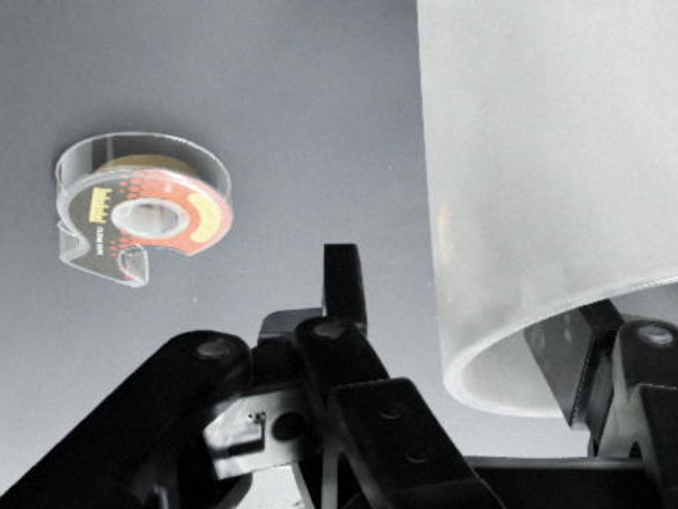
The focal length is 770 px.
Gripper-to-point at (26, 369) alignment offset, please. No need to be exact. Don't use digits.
Left: twenty-one centimetres, down: nineteen centimetres
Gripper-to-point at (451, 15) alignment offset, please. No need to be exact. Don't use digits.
Right: zero centimetres, up: five centimetres
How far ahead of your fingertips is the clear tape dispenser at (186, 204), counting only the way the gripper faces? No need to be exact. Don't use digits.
Thirteen centimetres
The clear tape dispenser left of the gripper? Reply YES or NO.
YES
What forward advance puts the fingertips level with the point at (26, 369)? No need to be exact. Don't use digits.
Twenty-seven centimetres
